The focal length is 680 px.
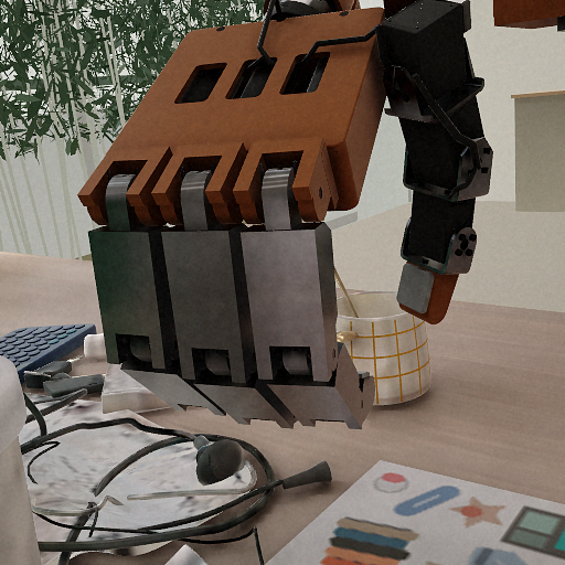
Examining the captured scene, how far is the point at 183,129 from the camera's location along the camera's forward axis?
31.9cm

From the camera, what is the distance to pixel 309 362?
0.292 meters

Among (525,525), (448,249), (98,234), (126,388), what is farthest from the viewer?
(126,388)

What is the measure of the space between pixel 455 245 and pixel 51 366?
0.485 m

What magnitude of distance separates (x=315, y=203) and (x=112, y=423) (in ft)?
1.073

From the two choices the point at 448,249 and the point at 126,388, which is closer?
the point at 448,249

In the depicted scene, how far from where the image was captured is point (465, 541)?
387mm

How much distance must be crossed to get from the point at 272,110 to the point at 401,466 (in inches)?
10.81

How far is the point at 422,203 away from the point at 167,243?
0.156 m

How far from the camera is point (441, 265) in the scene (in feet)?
1.264

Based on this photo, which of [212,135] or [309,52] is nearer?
[212,135]

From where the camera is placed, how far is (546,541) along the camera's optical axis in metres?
0.381

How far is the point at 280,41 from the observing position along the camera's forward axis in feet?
1.176

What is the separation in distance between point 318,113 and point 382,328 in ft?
0.914

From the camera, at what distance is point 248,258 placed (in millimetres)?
277

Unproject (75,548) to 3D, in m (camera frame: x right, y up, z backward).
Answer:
(-0.119, -0.154, -0.393)

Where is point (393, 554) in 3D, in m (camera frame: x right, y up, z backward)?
(0.062, -0.153, -0.383)

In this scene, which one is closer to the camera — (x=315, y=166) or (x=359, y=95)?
(x=315, y=166)

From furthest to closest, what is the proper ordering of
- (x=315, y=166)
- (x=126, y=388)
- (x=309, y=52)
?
1. (x=126, y=388)
2. (x=309, y=52)
3. (x=315, y=166)

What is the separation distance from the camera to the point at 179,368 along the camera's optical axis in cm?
31.8

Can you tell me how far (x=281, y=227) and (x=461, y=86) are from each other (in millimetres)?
145

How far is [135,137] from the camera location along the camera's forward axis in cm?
32.5

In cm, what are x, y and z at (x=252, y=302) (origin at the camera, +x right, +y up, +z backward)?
(-1.3, -0.8, -28.2)
